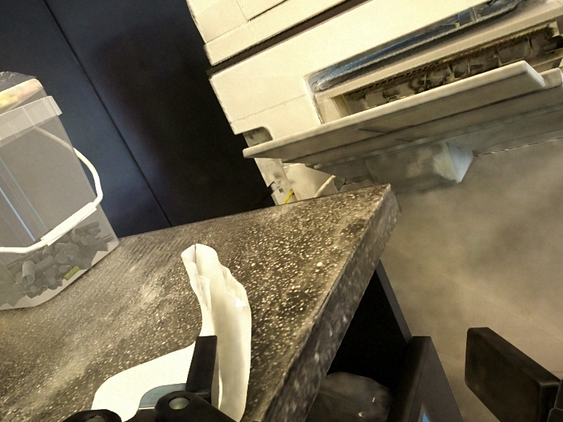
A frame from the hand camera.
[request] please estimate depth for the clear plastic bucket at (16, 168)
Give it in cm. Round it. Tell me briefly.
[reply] That's 53 cm.
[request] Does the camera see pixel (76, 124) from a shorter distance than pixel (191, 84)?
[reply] Yes
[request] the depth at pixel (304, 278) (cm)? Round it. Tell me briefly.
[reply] Its depth is about 35 cm.
